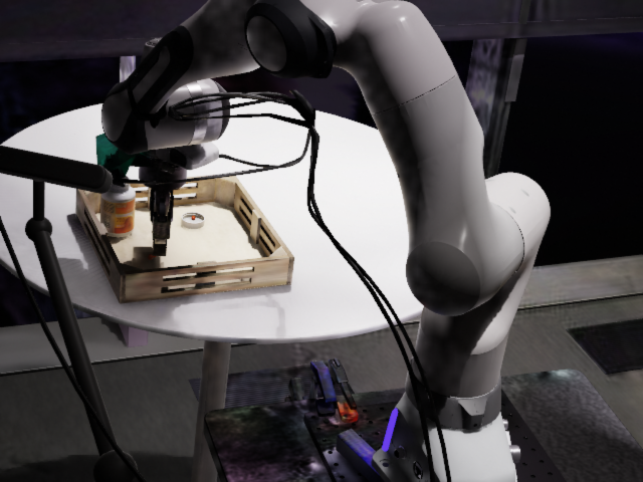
depth reading for point [479, 389]: 1.6 m
true distance point [188, 132] to point [54, 454]: 1.6 m
more remote of point [188, 132] and point [420, 112]: point [188, 132]
closer: point [131, 142] or point [52, 150]: point [131, 142]
depth to point [70, 443]: 3.3 m
distance camera to point [54, 454]: 3.2 m
point [479, 389] → point [420, 112] length: 0.4 m
